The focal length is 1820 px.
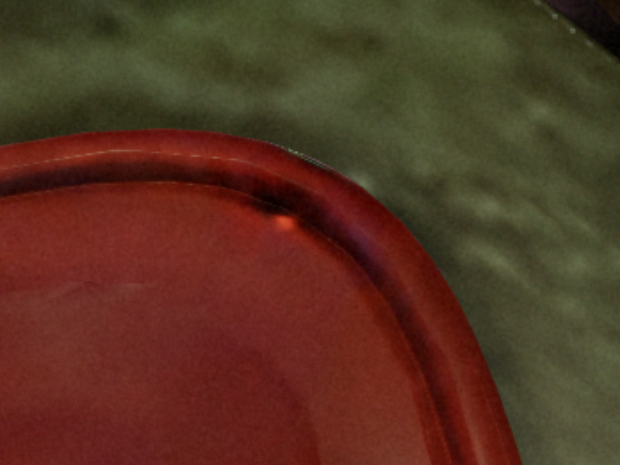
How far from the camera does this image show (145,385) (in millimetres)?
262

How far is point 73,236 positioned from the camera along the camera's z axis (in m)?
0.275

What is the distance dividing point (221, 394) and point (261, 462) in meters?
0.012

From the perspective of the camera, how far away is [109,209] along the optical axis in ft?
0.910

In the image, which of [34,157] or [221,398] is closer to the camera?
[221,398]

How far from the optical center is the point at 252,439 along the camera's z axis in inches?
10.04

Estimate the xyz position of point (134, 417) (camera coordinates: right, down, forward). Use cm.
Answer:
(-2.5, 2.6, 25.9)

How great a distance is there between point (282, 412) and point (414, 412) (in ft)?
0.061

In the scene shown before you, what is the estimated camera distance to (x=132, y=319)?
0.877ft

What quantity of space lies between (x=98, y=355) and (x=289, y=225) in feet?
0.114

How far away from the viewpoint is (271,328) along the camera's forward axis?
0.264 meters

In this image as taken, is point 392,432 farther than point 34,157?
No

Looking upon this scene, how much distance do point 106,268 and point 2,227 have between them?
0.059 ft

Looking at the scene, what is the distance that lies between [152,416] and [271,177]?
0.139 feet

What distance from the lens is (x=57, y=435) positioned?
0.258m

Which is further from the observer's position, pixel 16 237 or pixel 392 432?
pixel 16 237

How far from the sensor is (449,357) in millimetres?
256

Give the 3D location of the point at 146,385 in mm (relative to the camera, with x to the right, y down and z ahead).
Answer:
(-23, 22, 262)

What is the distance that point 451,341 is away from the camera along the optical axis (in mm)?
258

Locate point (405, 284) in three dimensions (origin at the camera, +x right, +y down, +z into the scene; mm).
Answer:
(14, 7, 264)

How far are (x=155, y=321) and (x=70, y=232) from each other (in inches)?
0.81
